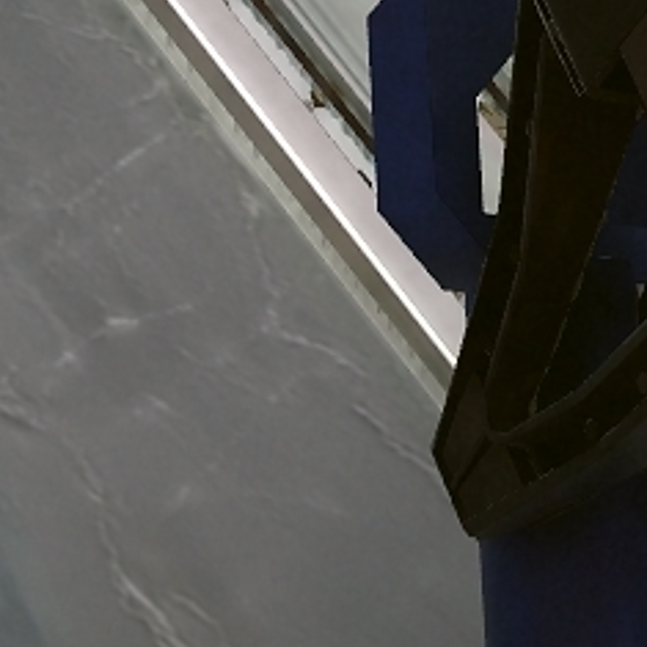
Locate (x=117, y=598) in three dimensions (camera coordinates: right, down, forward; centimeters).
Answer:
(-2.9, 3.9, 65.8)

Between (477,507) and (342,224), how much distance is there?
176 mm

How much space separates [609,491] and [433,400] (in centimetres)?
15.5

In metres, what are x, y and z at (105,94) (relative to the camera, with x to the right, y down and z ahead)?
(-0.033, -0.035, 0.716)

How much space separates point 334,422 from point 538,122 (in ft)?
0.559

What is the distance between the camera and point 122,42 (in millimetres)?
724

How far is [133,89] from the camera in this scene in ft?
2.358

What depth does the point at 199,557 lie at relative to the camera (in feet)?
2.193

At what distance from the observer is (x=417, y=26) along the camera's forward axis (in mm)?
555

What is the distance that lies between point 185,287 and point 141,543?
0.049 m

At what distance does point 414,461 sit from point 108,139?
0.068 meters

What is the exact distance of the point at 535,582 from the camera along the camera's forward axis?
54.9 cm

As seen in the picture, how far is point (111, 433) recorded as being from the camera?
676mm

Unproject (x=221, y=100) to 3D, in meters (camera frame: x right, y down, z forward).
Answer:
(-0.016, -0.035, 0.733)

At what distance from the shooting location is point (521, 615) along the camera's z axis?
1.802 feet

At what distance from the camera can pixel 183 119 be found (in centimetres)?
71.9

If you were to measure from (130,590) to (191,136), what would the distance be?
0.088 meters

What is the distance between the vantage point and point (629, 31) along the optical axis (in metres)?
0.473
